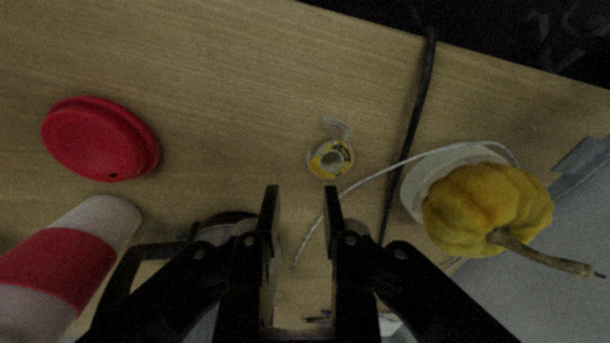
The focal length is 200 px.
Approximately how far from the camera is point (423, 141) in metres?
0.251

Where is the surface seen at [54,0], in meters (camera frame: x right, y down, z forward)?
(-0.197, -0.134, 0.154)

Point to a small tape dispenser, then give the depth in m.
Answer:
(340, 135), 0.216 m

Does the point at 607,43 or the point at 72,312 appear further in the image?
the point at 607,43

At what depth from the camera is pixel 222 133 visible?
225 millimetres

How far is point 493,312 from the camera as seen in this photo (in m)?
0.396

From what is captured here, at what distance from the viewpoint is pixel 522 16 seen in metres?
0.859

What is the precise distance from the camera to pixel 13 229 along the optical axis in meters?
0.280

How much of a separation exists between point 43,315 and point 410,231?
44.9 centimetres

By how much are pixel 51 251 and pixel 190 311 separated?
0.730 ft

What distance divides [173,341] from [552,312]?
0.541 meters

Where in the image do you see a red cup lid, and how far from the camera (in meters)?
(80, 139), 0.191 meters

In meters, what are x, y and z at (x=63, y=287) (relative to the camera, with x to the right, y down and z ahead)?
(-0.219, 0.105, 0.178)

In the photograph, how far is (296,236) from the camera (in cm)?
33.7

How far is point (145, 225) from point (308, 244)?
25.8 cm

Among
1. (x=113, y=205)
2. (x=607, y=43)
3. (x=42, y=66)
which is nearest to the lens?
(x=42, y=66)

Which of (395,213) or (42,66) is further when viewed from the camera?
(395,213)

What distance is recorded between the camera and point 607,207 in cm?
28.3

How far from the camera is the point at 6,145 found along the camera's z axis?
8.40 inches
